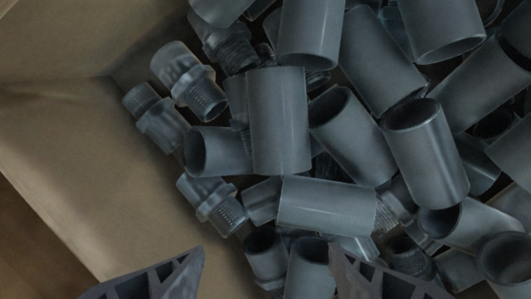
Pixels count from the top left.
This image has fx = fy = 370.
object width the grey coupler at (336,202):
2.7 cm
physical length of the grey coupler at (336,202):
4.8 cm
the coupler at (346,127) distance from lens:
17.0 cm
